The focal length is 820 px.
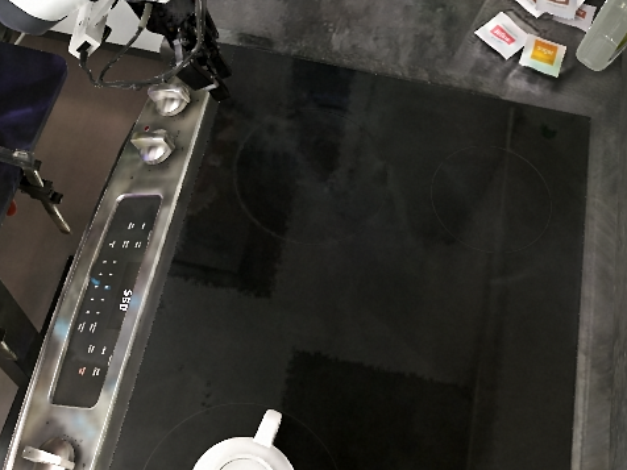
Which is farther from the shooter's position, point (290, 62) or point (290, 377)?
point (290, 62)

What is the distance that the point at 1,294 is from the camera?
1.36 meters

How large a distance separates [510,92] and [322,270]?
1.290 ft

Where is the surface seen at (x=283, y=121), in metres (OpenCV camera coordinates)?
(-0.041, -0.155, 1.111)

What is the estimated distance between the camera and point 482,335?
1003mm

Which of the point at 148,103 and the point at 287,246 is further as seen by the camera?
the point at 148,103

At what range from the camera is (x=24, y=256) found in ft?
6.50

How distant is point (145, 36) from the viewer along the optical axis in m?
2.05

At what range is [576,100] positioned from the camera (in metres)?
1.17

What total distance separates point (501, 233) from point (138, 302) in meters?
0.47

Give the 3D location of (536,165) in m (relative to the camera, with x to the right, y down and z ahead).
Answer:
(0.302, -0.094, 1.113)

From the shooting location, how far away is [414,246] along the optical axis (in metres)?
1.05

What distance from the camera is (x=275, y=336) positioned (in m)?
0.98

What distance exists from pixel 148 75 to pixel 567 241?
58.10 inches

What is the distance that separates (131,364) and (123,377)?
1.8cm

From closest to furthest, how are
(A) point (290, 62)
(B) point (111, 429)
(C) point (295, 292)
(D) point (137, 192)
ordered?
(B) point (111, 429), (C) point (295, 292), (D) point (137, 192), (A) point (290, 62)

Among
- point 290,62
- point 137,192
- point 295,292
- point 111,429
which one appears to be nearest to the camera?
point 111,429

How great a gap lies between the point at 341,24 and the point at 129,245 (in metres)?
0.45

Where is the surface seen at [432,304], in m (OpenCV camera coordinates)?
(0.147, 0.086, 1.014)

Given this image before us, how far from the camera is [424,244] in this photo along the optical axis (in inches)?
41.29

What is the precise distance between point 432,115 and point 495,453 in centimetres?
46.0

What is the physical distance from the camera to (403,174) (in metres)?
1.09

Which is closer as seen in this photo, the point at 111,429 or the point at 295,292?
the point at 111,429
